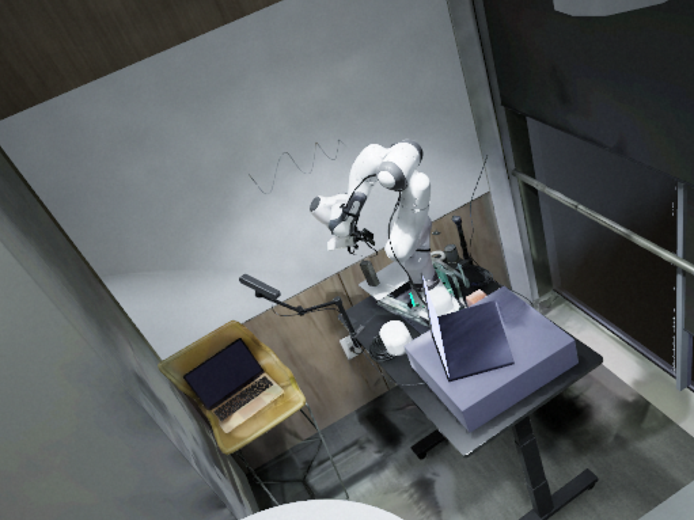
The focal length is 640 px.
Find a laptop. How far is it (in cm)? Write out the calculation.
Pixel: (223, 391)
Edge pixels: (204, 405), (259, 365)
Apparent size = sqrt((259 - 204)^2 + (405 - 365)^2) = 68 px
Actual size ≈ 31.0 cm
Distance from the camera = focal length * actual size / apparent size = 640 * 31.0 / 68 = 291.8 cm
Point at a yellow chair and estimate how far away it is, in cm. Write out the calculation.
Pixel: (261, 422)
Edge pixels: (223, 453), (302, 393)
Apparent size = sqrt((302 - 223)^2 + (453 - 393)^2) = 99 px
Actual size ≈ 41.7 cm
Distance from the camera = focal length * actual size / apparent size = 640 * 41.7 / 99 = 269.6 cm
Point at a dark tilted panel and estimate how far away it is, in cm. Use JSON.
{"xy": [469, 338], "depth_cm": 235.0}
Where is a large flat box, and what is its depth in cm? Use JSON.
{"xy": [548, 359], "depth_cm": 220.3}
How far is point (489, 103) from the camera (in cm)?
314.8
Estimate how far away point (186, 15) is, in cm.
235.7
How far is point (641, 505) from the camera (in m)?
2.868
